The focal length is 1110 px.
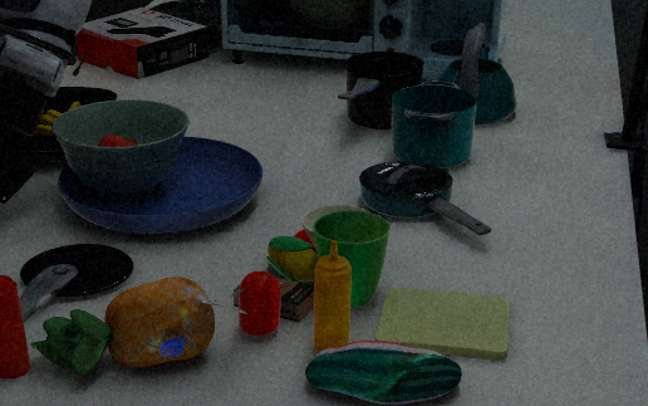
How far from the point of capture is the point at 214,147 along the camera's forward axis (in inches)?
57.63

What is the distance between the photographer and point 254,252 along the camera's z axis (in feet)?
4.12

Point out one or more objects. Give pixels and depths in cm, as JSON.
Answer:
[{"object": "light green rectangular slab", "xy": [460, 323], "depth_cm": 109.9}, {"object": "green bowl", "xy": [160, 130], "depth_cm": 142.8}, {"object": "large blue plate", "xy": [230, 185], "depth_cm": 140.9}, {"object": "watermelon slice", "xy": [415, 375], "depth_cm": 96.7}, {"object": "orange pineapple", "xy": [147, 314], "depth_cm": 100.2}]

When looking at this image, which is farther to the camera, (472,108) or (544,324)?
(472,108)

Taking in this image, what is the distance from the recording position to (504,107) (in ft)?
5.32

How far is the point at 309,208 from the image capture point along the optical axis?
53.66 inches

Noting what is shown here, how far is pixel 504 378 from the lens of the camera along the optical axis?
1.03m

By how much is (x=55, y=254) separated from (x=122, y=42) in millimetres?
659

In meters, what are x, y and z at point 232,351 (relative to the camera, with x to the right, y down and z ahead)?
(-0.087, 0.142, 1.067)

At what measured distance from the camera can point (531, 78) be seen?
1.82 metres

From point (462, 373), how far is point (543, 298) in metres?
0.17

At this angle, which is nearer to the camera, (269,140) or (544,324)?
(544,324)

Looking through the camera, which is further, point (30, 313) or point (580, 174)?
point (580, 174)

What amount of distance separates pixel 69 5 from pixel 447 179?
49.6 centimetres

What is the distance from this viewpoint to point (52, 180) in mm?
1437

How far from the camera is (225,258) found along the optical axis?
4.073 ft

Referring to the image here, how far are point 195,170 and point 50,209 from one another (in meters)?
0.20

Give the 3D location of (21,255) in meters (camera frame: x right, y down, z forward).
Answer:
(-0.340, 0.059, 1.245)
